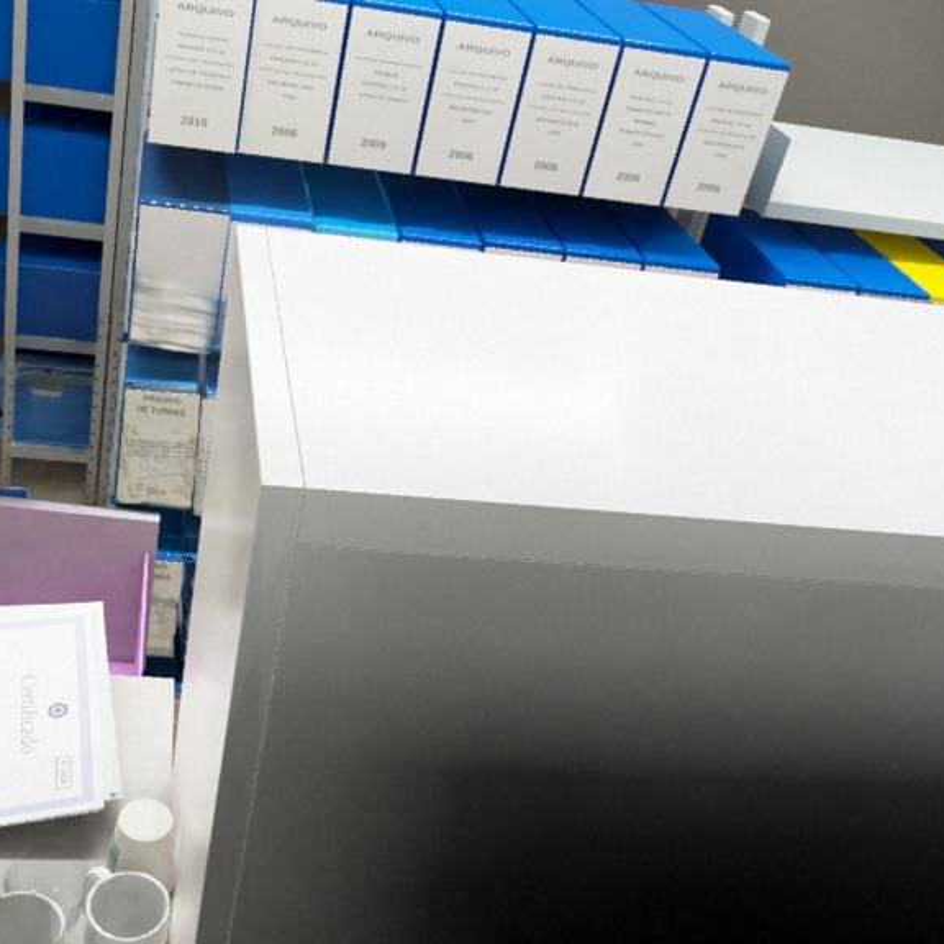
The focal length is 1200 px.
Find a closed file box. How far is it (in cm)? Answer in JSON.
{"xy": [156, 392], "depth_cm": 201.0}
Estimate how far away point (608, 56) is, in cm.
179.6
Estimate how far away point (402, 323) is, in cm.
87.7
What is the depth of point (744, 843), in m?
0.886
